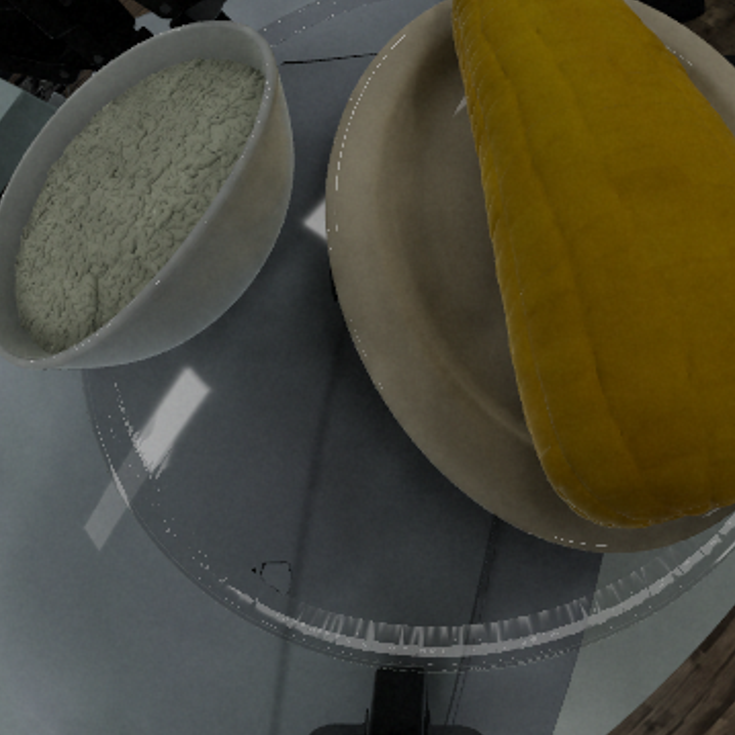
In the photo, does the spot at pixel (113, 695) appear to the left of the hand? Reply YES or NO.
YES.
Robot, is the spot at pixel (39, 607) under 8 cm from your finger tips? Reply YES or NO.
NO.
Is the gripper's aim off the spot at pixel (152, 652) by no more than 4 cm? Reply YES or NO.
NO.
How far must you still advance to be level with the spot at pixel (113, 695)? Roughly is fine.
2 cm.
Looking at this photo, what's the depth of the spot at pixel (152, 652)? Roughly is fine.
About 13 cm from the camera.
